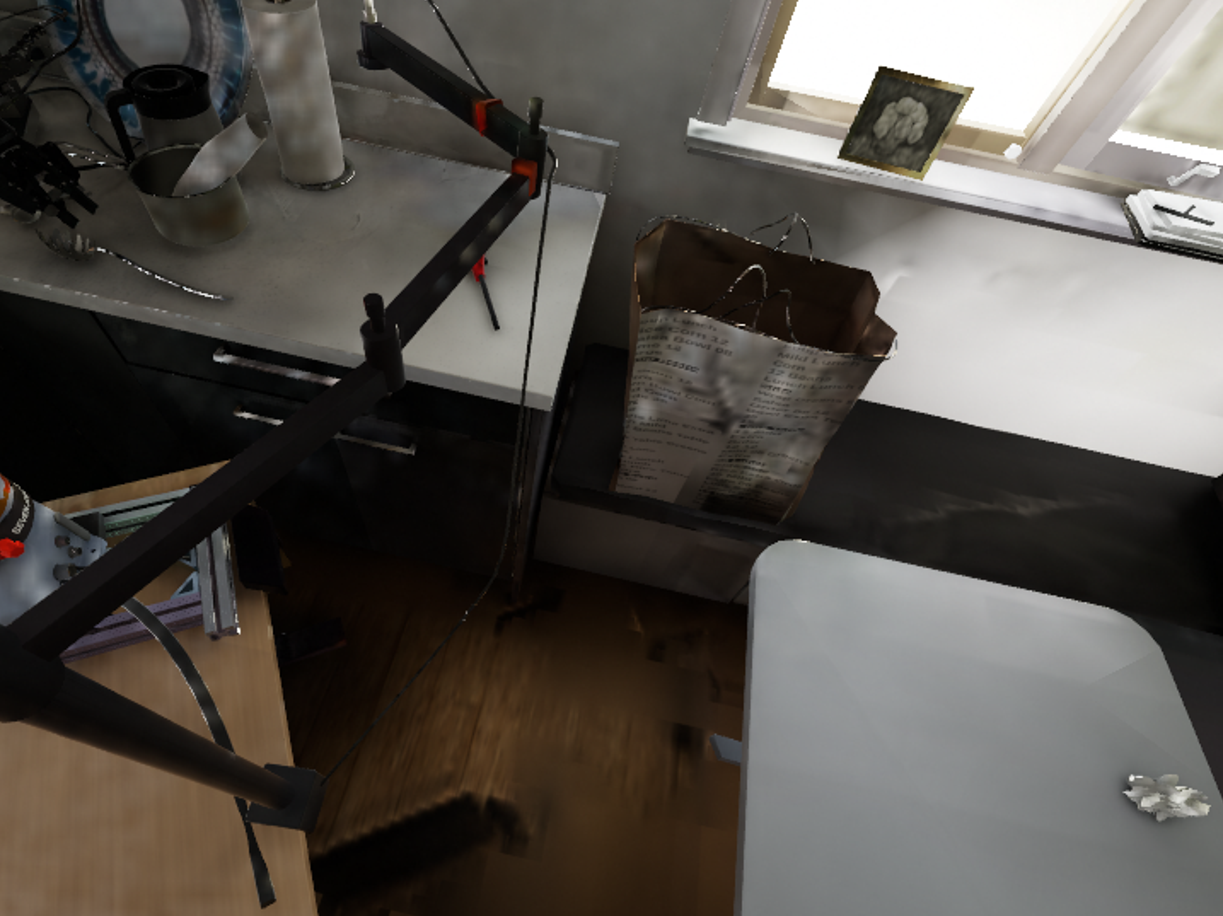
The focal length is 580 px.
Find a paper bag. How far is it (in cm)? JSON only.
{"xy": [732, 432], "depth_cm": 115.6}
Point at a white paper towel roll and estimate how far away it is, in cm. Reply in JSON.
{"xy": [304, 98], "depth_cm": 106.9}
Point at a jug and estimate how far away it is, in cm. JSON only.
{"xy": [183, 116], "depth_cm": 103.9}
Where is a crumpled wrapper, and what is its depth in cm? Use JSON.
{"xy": [1162, 807], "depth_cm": 85.1}
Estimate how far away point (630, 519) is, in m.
1.541
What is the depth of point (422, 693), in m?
1.589
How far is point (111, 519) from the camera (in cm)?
92.4
